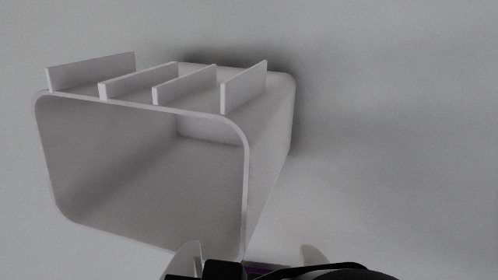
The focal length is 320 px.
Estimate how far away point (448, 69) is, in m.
0.16
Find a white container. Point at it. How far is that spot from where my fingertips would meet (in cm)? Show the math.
Where the fingertips would meet: at (255, 246), depth ~ 10.4 cm
White container: at (142, 158), depth ~ 19.4 cm
Forward = object depth - fingertip depth = 19.4 - 10.4 = 9.0 cm
Right of the fingertips ~ -6.7 cm
Down from the fingertips ~ -2.3 cm
Total distance = sqrt(forward**2 + right**2 + down**2) = sqrt(9.0**2 + (-6.7)**2 + (-2.3)**2) = 11.5 cm
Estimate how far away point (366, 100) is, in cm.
18.2
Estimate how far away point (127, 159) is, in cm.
18.5
